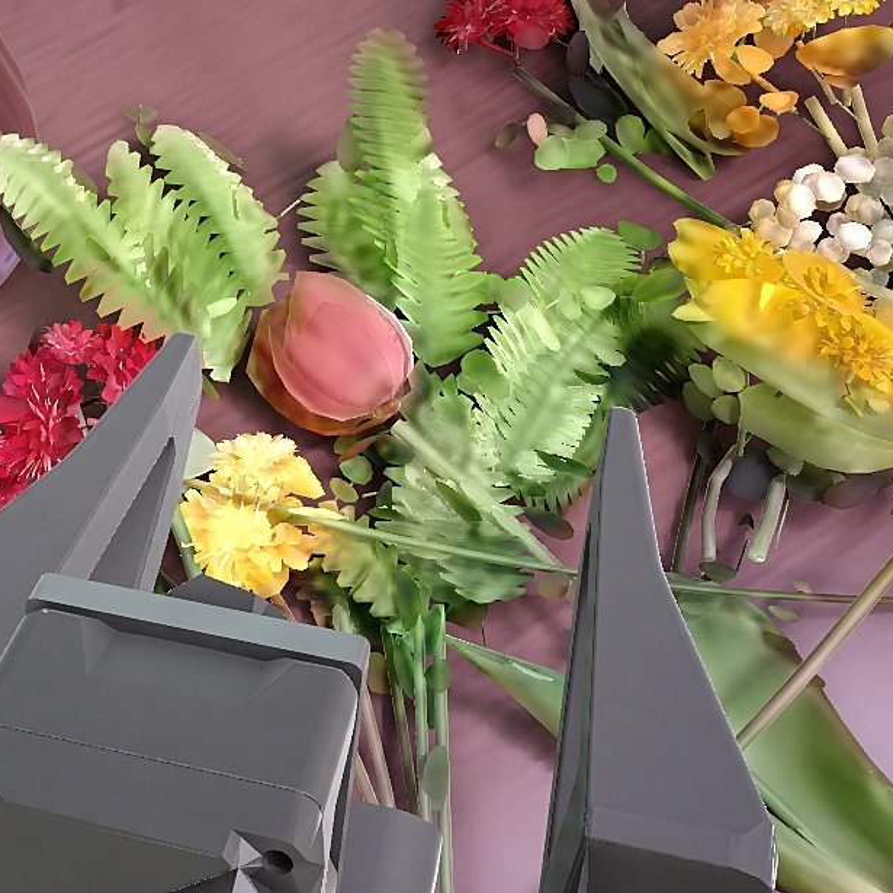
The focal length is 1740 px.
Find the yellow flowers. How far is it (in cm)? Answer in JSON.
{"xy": [799, 337], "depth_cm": 45.0}
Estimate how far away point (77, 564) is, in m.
0.215
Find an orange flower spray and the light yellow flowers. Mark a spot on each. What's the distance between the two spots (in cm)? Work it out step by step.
Orange flower spray: at (699, 116), depth ≈ 51.5 cm
Light yellow flowers: at (251, 530), depth ≈ 46.0 cm
Offset across the image ≈ 18.0 cm
Depth offset = 51.5 - 46.0 = 5.5 cm
Total distance = sqrt(offset across the image^2 + depth offset^2) = sqrt(18.0^2 + 5.5^2) = 18.8 cm
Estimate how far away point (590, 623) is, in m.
0.209
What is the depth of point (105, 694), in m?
0.118
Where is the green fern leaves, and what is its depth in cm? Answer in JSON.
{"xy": [530, 384], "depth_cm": 48.3}
